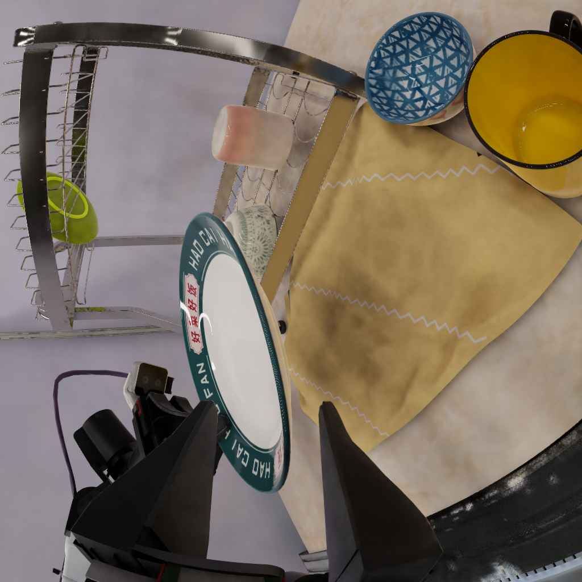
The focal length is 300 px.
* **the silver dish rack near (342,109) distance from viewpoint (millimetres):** 264
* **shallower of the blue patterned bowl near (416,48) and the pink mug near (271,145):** blue patterned bowl
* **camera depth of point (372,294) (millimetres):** 303
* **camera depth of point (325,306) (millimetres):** 383
